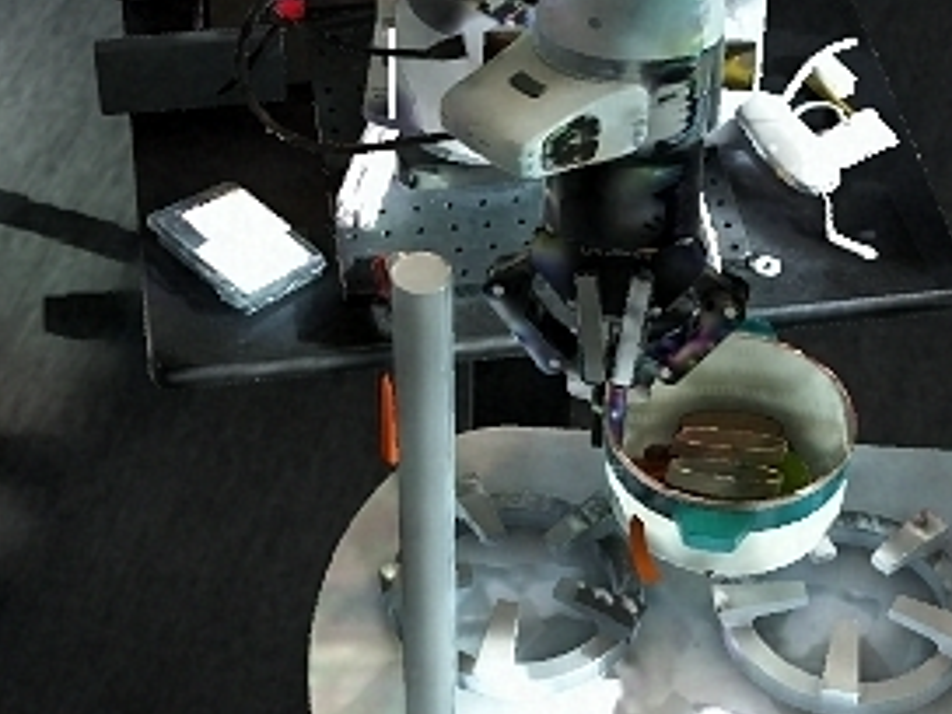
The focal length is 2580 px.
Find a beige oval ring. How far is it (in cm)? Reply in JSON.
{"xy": [757, 449], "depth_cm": 127.8}
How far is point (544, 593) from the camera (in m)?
1.339
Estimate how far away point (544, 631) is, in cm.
132.0
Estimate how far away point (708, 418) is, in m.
1.341
